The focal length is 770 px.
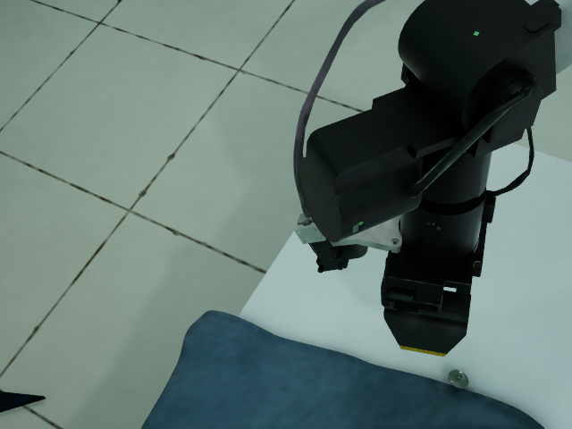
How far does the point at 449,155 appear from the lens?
0.43 metres

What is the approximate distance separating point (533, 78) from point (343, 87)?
0.91m

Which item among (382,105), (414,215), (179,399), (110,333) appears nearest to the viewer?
(382,105)

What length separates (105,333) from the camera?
44.43 inches

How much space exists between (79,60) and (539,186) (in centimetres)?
98.3

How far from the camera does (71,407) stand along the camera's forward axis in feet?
3.52

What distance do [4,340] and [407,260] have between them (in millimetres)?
797

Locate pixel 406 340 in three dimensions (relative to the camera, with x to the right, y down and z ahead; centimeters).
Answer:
(8.9, 9.3, 57.2)

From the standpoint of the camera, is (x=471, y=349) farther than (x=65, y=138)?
No

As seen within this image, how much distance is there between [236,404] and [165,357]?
432 mm

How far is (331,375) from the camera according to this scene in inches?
26.71

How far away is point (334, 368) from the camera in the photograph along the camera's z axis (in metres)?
0.68

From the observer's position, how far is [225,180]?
1247 millimetres

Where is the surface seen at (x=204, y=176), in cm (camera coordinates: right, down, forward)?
(-13.3, -6.2, 126.0)

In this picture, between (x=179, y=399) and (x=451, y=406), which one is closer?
(x=451, y=406)

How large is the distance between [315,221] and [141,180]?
819 millimetres

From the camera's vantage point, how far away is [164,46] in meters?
1.45

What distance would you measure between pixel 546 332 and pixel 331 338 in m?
0.19

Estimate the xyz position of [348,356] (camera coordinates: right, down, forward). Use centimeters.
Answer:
(5.6, 12.7, 69.2)

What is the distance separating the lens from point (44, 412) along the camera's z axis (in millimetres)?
1076

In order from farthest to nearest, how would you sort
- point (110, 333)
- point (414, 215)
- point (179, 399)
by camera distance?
point (110, 333), point (179, 399), point (414, 215)

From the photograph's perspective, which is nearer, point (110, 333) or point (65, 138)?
point (110, 333)

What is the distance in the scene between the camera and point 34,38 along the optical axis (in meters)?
1.52
